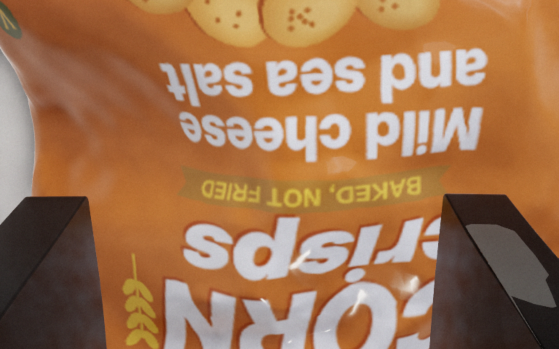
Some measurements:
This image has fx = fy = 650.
Give the straight-line distance between point 549,1 and the tool tip.
[A] 0.131 meters
[B] 0.072 meters
B
Operator question: is point 330,209 on the right of the gripper?
[A] No
[B] Yes
B
How should I move — left/right, up/down — so the gripper aims at point 162,294?
[A] 0.022 meters left and 0.030 meters up
[B] 0.022 meters right and 0.030 meters down
[C] 0.022 meters right and 0.030 meters up
[D] 0.022 meters left and 0.030 meters down
D
Looking at this photo, what's the depth of point 330,209?
[A] 0.115 meters
[B] 0.058 meters
[C] 0.082 meters
[D] 0.042 meters
A
